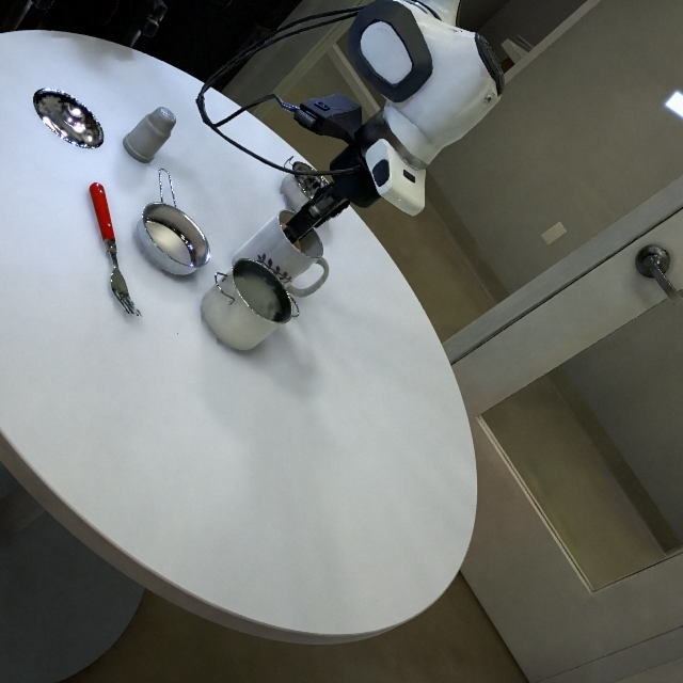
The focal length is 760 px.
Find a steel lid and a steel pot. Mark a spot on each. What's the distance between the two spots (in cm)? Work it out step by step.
Steel lid: pixel (68, 113), depth: about 93.4 cm
Steel pot: pixel (238, 308), depth: about 88.4 cm
Gap in the image plane: about 32.4 cm
Depth gap = 93.4 - 88.4 = 5.0 cm
Straight-line distance = sqrt(gap in the image plane^2 + depth gap^2) = sqrt(32.4^2 + 5.0^2) = 32.8 cm
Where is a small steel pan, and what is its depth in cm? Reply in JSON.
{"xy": [176, 247], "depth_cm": 95.6}
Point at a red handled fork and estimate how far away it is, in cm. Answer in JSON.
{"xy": [109, 238], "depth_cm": 85.5}
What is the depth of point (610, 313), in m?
2.036
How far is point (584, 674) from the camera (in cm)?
221.0
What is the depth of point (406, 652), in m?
1.986
